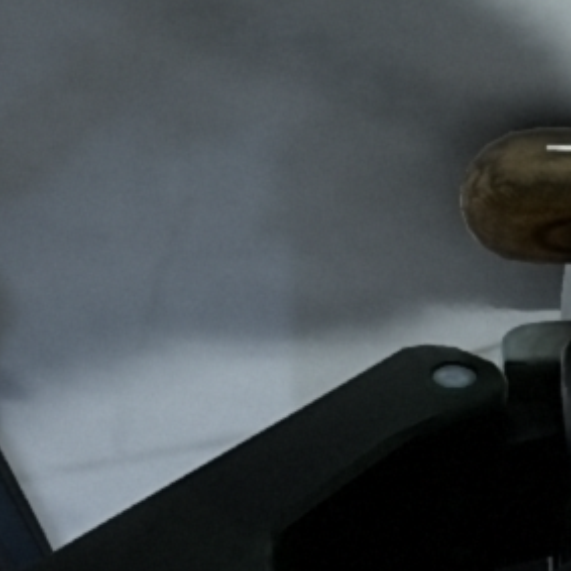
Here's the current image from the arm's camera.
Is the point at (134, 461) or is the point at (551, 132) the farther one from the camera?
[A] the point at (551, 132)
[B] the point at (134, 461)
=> [B]
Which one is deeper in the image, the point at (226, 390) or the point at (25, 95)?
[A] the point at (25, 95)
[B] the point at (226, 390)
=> [B]
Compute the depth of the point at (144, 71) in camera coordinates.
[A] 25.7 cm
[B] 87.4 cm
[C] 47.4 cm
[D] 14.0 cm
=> [D]
